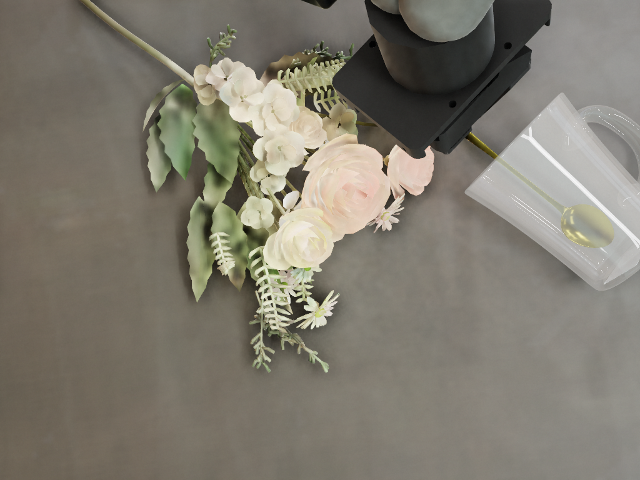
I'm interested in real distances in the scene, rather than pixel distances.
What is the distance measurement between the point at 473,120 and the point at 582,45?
0.482 ft

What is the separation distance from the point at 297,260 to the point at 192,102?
0.138 meters

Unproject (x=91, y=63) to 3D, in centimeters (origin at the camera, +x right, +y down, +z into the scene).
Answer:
(-17.6, -13.6, 51.2)

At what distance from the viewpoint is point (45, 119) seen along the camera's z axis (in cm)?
51.2

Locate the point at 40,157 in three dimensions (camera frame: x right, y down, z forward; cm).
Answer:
(-21.3, -6.3, 50.8)

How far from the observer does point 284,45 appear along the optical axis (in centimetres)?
48.5

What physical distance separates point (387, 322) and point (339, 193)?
0.346 feet

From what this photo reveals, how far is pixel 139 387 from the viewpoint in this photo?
0.468 metres

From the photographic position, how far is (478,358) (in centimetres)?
42.9

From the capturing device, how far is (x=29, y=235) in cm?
50.1

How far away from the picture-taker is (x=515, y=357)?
425 millimetres

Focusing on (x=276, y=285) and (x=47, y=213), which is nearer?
(x=276, y=285)

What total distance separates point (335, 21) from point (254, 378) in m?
0.259

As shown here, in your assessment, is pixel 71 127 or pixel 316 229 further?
pixel 71 127

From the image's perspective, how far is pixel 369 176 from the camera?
0.395 meters

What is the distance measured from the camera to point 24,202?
1.658 ft

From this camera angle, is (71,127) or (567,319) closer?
(567,319)
